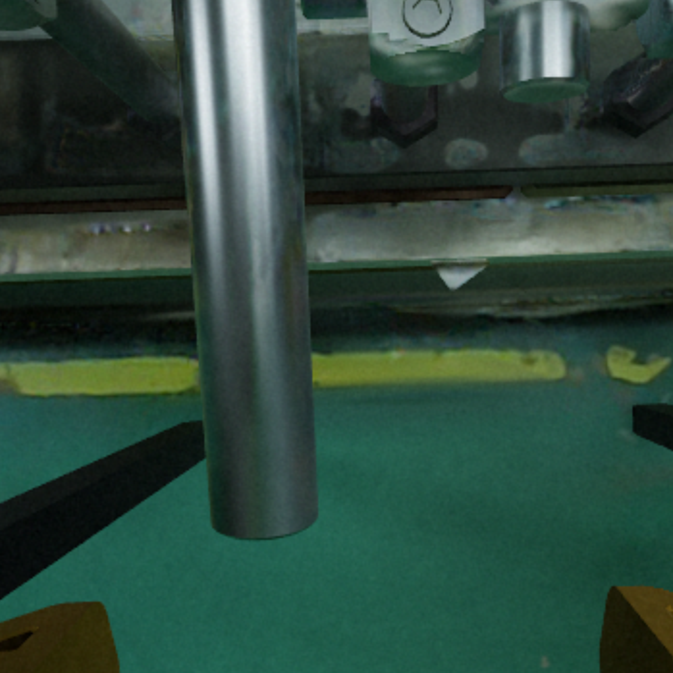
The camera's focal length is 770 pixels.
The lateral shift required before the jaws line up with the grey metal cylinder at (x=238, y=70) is 2.3 cm to the left.
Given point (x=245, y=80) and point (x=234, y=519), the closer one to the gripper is point (x=234, y=519).
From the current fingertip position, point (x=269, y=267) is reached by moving 1.9 cm to the left, 1.8 cm up and 7.9 cm forward.
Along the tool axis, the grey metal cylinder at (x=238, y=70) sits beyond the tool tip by 8.9 cm.
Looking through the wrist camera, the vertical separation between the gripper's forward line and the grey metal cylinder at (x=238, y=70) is 5.3 cm up.
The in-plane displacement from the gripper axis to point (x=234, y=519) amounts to 2.9 cm to the left and 3.4 cm down.
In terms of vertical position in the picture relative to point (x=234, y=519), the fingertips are further down.
